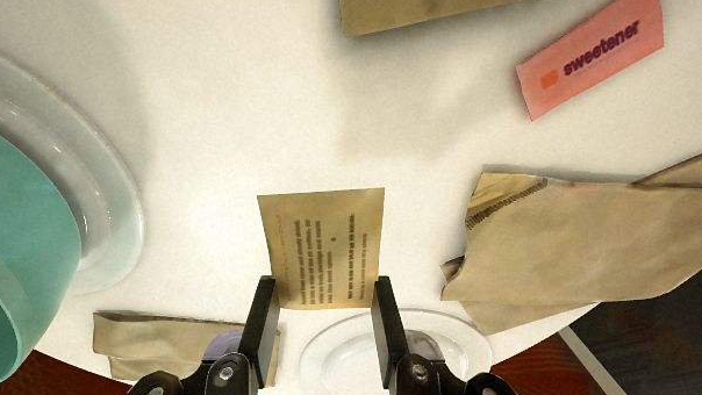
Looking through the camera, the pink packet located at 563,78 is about 14.6 centimeters away.
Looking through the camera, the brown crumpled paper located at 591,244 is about 19.2 centimeters away.
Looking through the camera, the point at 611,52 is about 14.3 centimeters away.
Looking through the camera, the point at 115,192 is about 16.0 centimeters away.
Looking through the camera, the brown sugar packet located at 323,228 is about 10.0 centimeters away.
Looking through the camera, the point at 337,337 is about 24.5 centimeters away.
